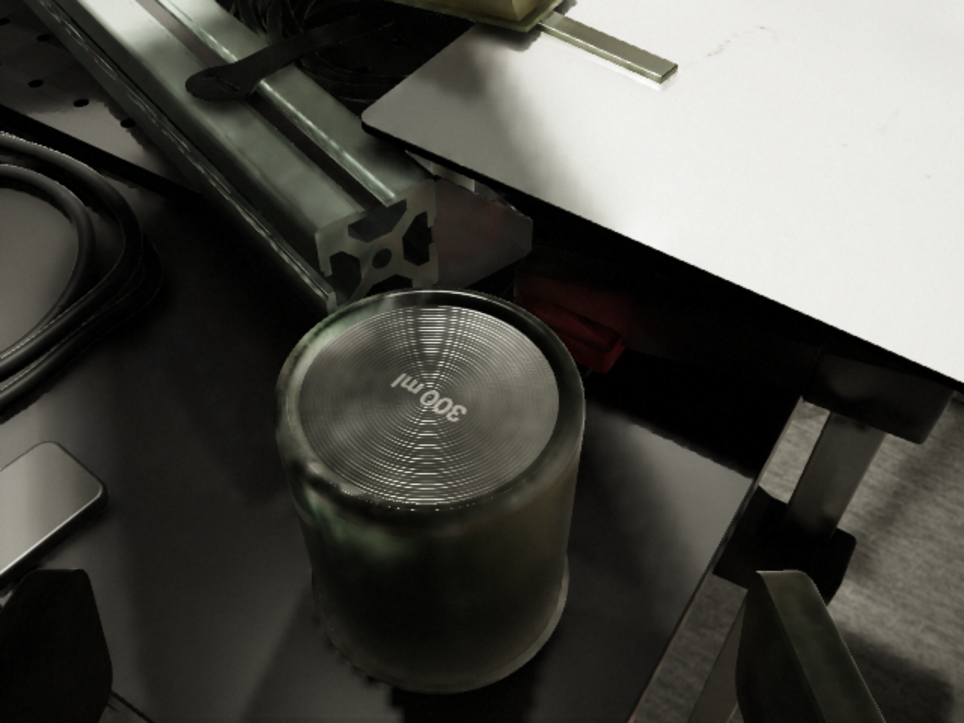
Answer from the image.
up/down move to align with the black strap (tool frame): Up 1.9 inches
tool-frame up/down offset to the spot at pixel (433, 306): Up 0.5 inches
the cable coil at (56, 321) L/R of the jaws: Left
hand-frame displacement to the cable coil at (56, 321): Left 4.6 inches, then down 0.8 inches, then forward 5.5 inches
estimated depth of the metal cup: 6.7 inches
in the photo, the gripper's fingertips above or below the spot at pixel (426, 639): Above
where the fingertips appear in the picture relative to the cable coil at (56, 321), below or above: Below
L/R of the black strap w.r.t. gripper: Left
